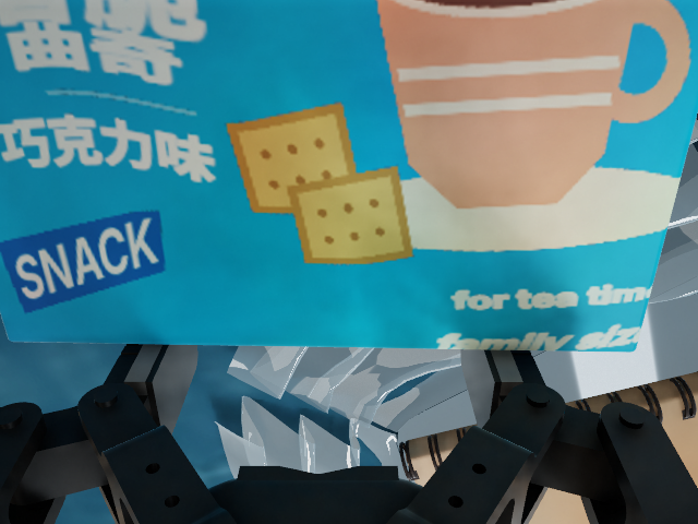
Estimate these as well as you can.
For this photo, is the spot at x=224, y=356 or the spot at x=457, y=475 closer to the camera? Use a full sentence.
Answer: Of the spot at x=224, y=356 and the spot at x=457, y=475, the lower depth value goes to the spot at x=457, y=475.
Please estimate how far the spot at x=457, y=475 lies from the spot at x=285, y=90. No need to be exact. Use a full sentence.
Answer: Taking depth into account, the spot at x=457, y=475 and the spot at x=285, y=90 are 8 cm apart.
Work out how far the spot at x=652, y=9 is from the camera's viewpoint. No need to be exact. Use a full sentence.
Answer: The spot at x=652, y=9 lies at roughly 11 cm from the camera.
